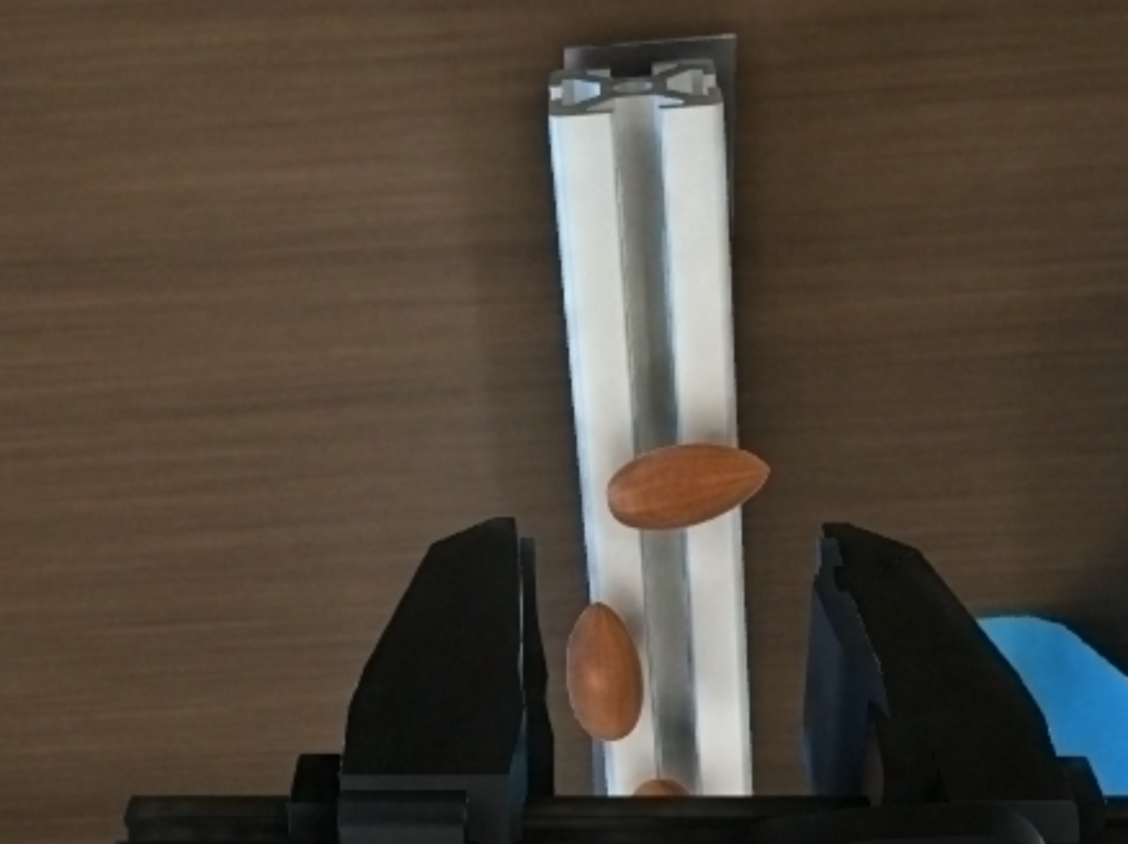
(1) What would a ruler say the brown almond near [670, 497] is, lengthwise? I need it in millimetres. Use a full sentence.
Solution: A ruler laid along the brown almond near [670, 497] would read about 20 millimetres.
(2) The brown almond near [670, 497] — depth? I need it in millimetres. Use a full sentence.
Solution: The camera is separated from the brown almond near [670, 497] by 211 millimetres.
